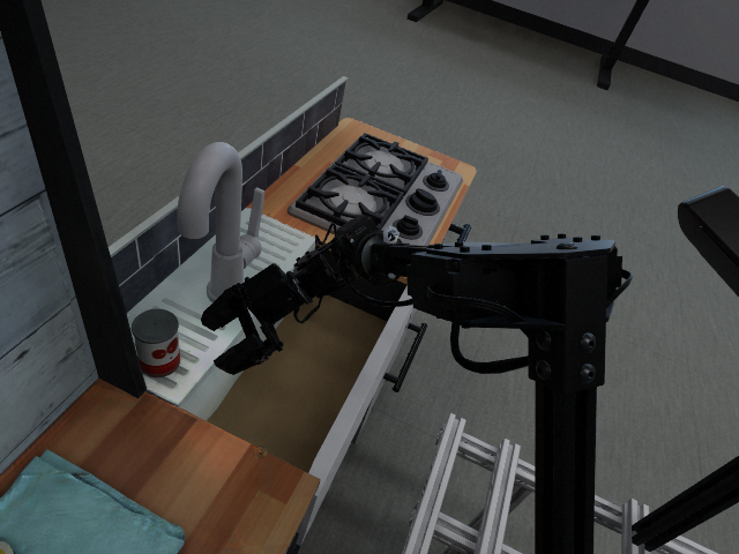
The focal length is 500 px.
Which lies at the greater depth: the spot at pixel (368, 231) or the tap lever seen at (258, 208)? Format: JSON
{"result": "tap lever seen at (258, 208)"}

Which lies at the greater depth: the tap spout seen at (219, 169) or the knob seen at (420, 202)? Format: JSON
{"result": "knob"}

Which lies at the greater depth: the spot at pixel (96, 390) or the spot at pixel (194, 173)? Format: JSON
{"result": "spot at pixel (96, 390)"}

